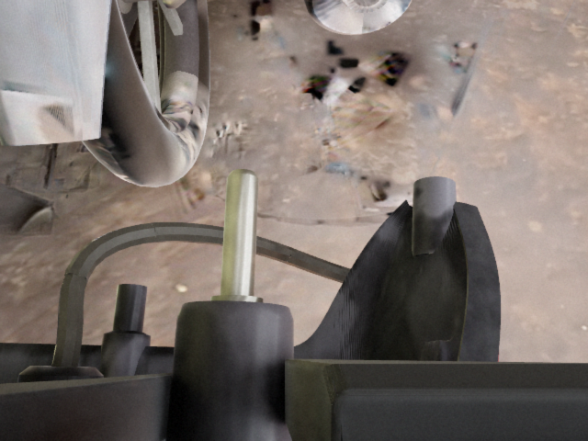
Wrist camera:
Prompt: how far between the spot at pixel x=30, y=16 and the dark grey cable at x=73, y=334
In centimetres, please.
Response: My estimate is 30.8 cm.

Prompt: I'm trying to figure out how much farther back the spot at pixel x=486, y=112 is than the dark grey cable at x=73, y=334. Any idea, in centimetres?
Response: It's 87.9 cm deeper.

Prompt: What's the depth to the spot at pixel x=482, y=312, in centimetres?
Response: 13.2 cm from the camera.

